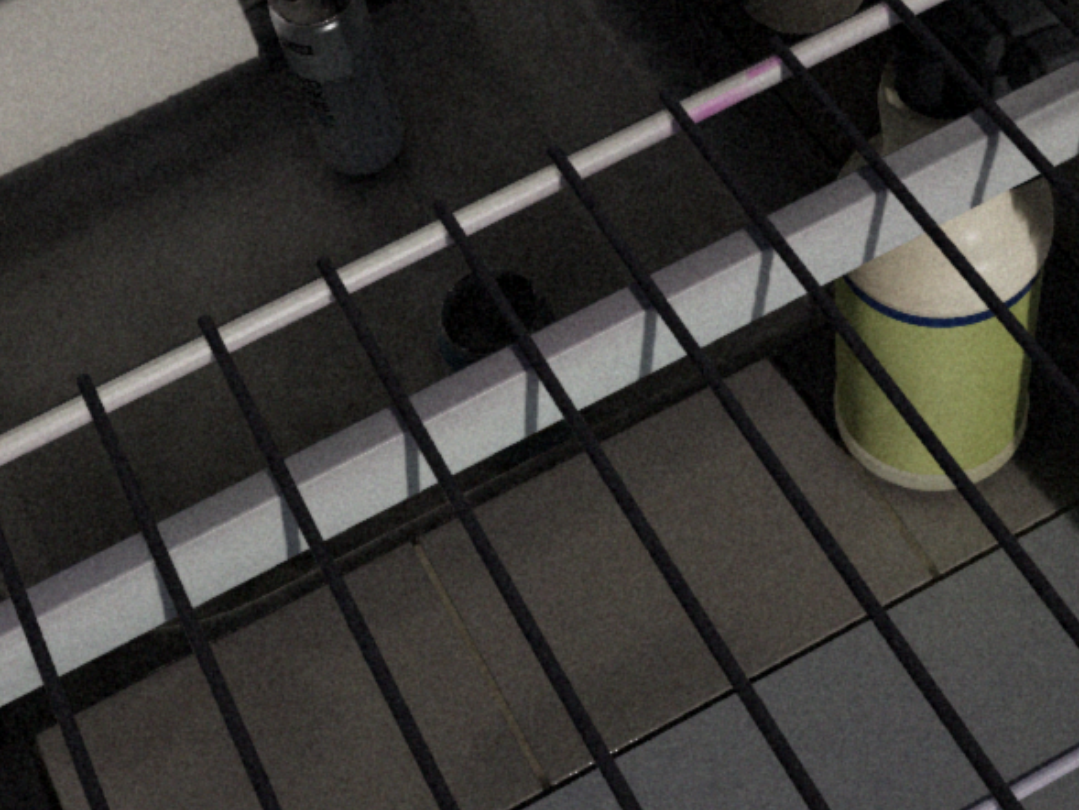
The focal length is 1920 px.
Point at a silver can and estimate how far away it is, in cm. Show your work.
Position in the image: (305, 26)
Opposite edges: (293, 80), (379, 51)
Size in the image = √((379 - 293)² + (80 - 51)²) = 91 px
Actual size ≈ 5.6 cm
Depth = focal length · actual size / size in the image = 1920 · 5.6 / 91 = 118.2 cm
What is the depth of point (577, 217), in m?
1.206
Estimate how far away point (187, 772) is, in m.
0.677
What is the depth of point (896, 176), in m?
0.363
